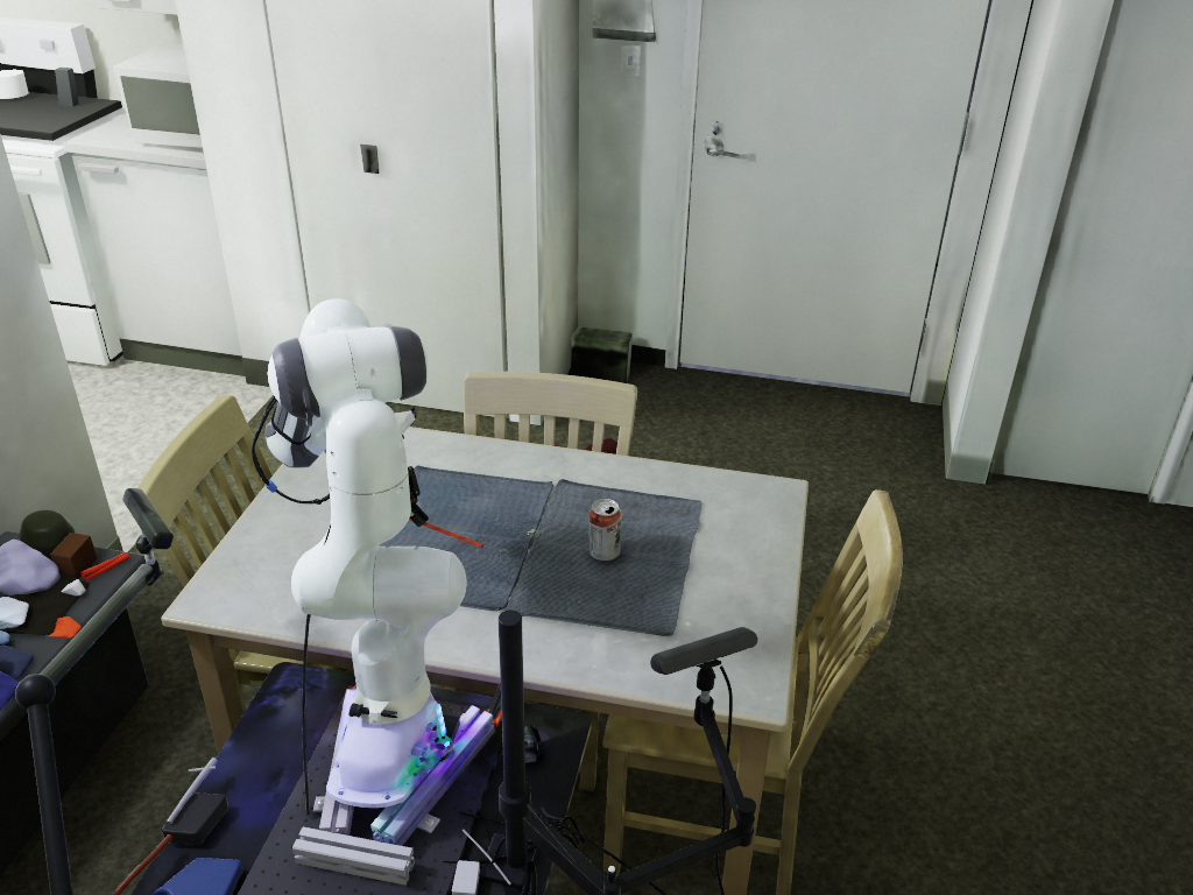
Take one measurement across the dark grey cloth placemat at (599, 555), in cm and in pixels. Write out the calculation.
Physical span ≈ 33.1 cm
Edges: (531, 545), (687, 570)
Apparent span = √((687 − 531)² + (570 − 545)²) = 158 px
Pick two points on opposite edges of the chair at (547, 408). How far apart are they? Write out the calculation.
Physical span ≈ 41.7 cm
Edges: (463, 397), (633, 420)
Apparent span = √((633 − 463)² + (420 − 397)²) = 172 px
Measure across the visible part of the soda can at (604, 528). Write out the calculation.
Physical span ≈ 12.8 cm
Edges: (604, 498), (604, 560)
Apparent span = 560 − 498 = 62 px
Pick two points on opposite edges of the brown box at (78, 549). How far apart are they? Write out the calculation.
Physical span ≈ 10.4 cm
Edges: (59, 571), (90, 538)
Apparent span = √((90 − 59)² + (571 − 538)²) = 45 px
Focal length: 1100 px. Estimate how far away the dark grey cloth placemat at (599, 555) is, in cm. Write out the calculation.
Depth = focal length × physical span ÷ apparent span = 1100 × 33.1 ÷ 158 = 230.4 cm
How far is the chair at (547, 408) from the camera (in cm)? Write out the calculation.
Depth = focal length × physical span ÷ apparent span = 1100 × 41.7 ÷ 172 = 266.7 cm
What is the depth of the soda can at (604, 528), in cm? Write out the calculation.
Depth = focal length × physical span ÷ apparent span = 1100 × 12.8 ÷ 62 = 227.1 cm
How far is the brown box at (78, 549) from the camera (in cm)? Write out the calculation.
Depth = focal length × physical span ÷ apparent span = 1100 × 10.4 ÷ 45 = 254.2 cm
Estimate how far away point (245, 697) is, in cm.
295.3
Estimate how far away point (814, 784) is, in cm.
274.6
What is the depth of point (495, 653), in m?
2.060
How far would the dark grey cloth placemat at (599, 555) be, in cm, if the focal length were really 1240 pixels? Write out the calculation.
Depth = focal length × physical span ÷ apparent span = 1240 × 33.1 ÷ 158 = 259.8 cm
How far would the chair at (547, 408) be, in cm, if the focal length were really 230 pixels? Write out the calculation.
Depth = focal length × physical span ÷ apparent span = 230 × 41.7 ÷ 172 = 55.8 cm
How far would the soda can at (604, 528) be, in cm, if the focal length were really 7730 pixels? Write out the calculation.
Depth = focal length × physical span ÷ apparent span = 7730 × 12.8 ÷ 62 = 1595.9 cm
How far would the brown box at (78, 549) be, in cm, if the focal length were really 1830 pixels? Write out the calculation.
Depth = focal length × physical span ÷ apparent span = 1830 × 10.4 ÷ 45 = 422.9 cm
